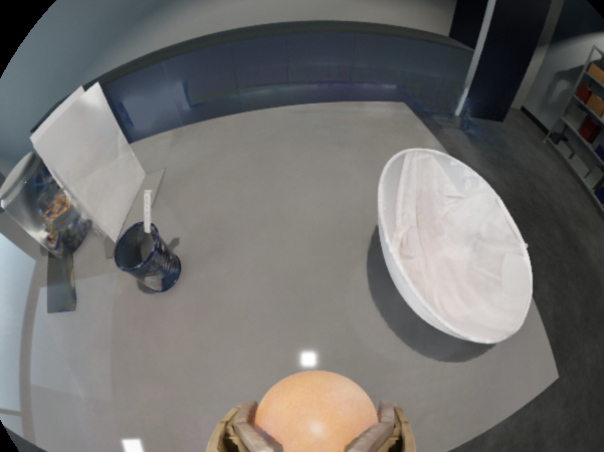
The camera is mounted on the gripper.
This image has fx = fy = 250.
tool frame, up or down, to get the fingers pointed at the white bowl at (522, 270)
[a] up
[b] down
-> a
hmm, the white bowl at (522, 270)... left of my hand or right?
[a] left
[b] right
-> b
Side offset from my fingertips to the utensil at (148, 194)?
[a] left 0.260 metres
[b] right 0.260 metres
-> a
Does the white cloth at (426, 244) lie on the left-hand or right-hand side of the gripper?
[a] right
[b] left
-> a
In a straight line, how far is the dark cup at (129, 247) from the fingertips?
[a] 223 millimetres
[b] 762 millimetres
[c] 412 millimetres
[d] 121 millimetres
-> c
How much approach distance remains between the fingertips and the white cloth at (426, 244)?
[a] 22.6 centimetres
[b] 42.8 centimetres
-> a
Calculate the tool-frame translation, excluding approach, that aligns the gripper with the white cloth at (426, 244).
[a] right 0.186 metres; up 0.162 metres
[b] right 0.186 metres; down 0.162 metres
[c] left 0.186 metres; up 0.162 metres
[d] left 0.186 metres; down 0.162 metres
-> a
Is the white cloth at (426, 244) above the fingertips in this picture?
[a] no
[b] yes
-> b
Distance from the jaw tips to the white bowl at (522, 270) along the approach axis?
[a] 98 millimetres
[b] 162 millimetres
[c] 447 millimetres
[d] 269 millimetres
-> b
